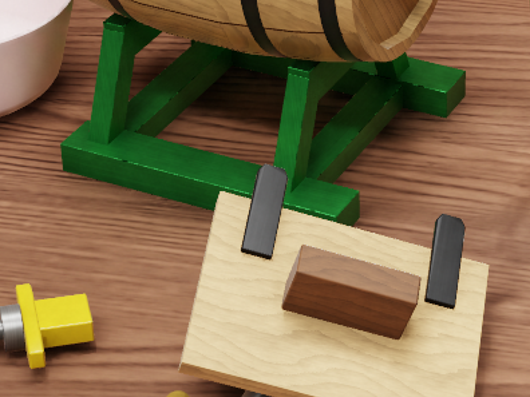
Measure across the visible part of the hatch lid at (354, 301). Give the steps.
Actual size ≈ 10.8 cm
Endpoints: (203, 263), (481, 334)
Size in pixels = sqrt((481 - 203)^2 + (334 - 263)^2) = 287 px
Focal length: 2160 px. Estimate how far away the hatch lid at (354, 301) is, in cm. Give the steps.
Distance from the camera = focal length * actual size / size in pixels = 2160 * 10.8 / 287 = 81.3 cm
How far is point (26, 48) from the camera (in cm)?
94.4
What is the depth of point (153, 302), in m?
0.863
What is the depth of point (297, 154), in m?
0.902
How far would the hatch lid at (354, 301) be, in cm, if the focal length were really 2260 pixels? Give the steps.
Distance from the camera = focal length * actual size / size in pixels = 2260 * 10.8 / 287 = 85.0 cm
